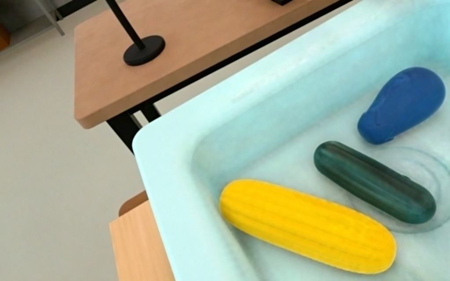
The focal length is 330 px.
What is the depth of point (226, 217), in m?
0.20
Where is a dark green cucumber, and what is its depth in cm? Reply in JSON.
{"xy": [365, 184], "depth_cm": 17.9}
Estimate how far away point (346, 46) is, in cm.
21.5
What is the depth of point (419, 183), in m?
0.19
